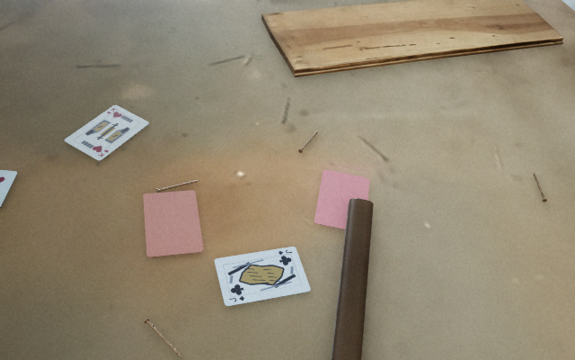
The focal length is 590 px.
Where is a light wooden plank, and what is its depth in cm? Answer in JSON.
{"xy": [403, 42], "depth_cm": 91.9}
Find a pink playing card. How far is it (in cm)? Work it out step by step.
Pixel: (168, 220)
Endpoints: (144, 225), (199, 220)
Size in pixels = sqrt((199 - 144)**2 + (225 - 220)**2) = 55 px
Actual size ~ 5.7 cm
Distance from the camera = focal length * actual size / size in pixels = 590 * 5.7 / 55 = 61.1 cm
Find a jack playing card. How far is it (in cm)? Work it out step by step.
Pixel: (245, 274)
Endpoints: (219, 283), (302, 268)
Size in pixels = sqrt((302 - 219)**2 + (283 - 268)**2) = 84 px
Actual size ~ 8.6 cm
Distance from the camera = focal length * actual size / size in pixels = 590 * 8.6 / 84 = 60.4 cm
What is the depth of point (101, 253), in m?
0.595
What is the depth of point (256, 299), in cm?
57.5
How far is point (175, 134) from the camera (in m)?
0.730
